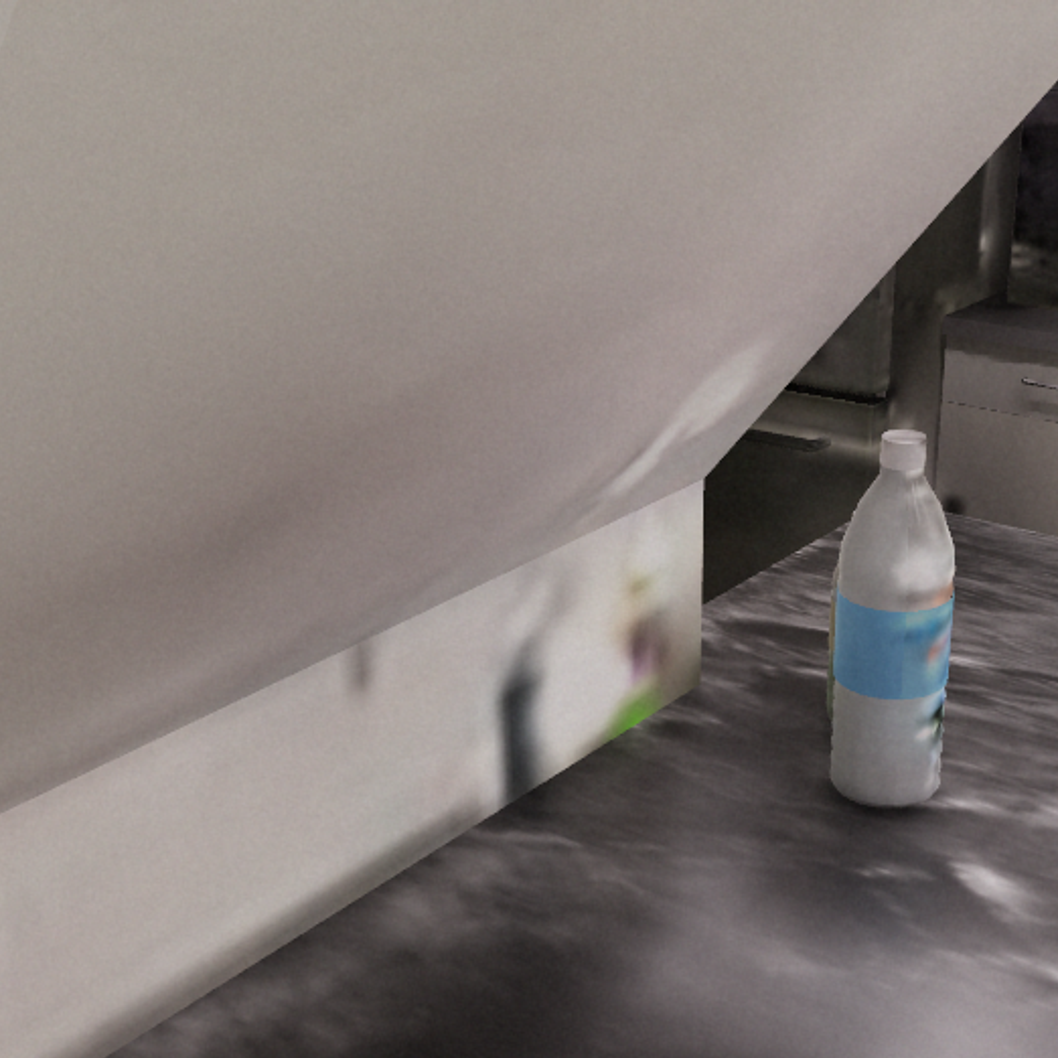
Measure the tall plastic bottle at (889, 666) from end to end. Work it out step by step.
True size ~ 27.1 cm
Endpoints: (879, 806), (907, 429)
Size in the image = sqrt((907 - 879)**2 + (806 - 429)**2) = 378 px
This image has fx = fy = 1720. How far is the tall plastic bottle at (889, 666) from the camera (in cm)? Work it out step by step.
Depth = focal length * true size / size in the image = 1720 * 27.1 / 378 = 123.3 cm
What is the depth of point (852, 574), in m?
1.17
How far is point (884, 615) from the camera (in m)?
1.16
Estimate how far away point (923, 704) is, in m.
1.20
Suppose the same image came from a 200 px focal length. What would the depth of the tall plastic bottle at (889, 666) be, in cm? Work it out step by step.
Depth = focal length * true size / size in the image = 200 * 27.1 / 378 = 14.3 cm
